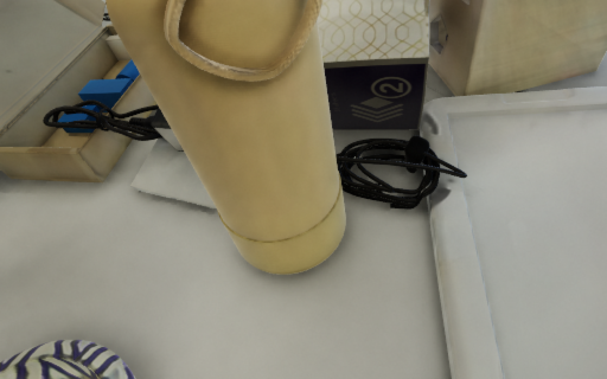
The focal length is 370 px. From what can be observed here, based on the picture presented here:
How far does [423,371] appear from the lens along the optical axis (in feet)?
0.724

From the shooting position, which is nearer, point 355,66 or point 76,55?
point 355,66

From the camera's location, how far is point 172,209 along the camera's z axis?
1.116 ft

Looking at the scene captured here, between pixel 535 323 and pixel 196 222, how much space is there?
0.859 feet

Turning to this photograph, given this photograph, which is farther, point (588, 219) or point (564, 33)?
point (564, 33)

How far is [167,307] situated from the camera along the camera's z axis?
0.276 metres

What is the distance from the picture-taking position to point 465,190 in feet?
0.952

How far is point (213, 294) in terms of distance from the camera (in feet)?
0.908

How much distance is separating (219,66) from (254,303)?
18.3cm

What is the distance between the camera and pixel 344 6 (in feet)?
0.910

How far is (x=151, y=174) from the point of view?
356mm

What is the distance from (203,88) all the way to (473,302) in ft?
0.659

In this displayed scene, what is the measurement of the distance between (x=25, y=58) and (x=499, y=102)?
536mm

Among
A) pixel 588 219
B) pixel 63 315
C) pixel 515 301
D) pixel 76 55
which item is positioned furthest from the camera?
pixel 76 55

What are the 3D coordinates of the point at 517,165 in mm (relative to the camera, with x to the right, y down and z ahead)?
(173, -20, 297)

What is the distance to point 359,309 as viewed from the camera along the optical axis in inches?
9.89

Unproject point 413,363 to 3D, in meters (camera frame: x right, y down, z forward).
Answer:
(0.067, 0.106, 0.225)

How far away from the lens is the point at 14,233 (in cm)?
35.3

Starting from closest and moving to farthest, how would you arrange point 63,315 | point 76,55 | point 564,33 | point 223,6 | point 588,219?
1. point 223,6
2. point 588,219
3. point 63,315
4. point 564,33
5. point 76,55

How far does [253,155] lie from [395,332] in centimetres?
14.9

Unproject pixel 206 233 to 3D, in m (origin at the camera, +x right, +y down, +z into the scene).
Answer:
(-0.083, 0.038, 0.315)

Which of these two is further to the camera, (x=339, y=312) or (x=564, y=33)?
(x=564, y=33)

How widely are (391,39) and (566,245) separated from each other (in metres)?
0.185
